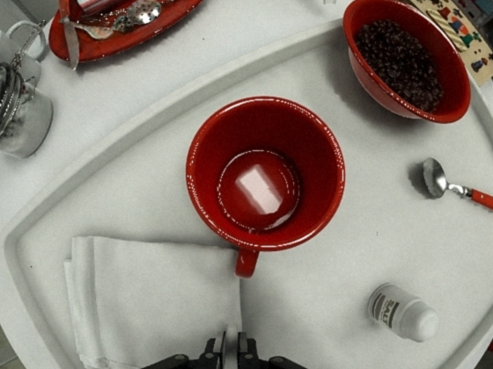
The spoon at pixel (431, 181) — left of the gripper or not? nope
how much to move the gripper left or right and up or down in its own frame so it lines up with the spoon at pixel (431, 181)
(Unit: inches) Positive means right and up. [8.3, 5.3]
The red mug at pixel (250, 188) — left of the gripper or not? nope
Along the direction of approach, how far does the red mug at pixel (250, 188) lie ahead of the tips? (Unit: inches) 0.9
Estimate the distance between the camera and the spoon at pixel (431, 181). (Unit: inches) 8.3
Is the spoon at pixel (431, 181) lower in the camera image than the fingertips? nope
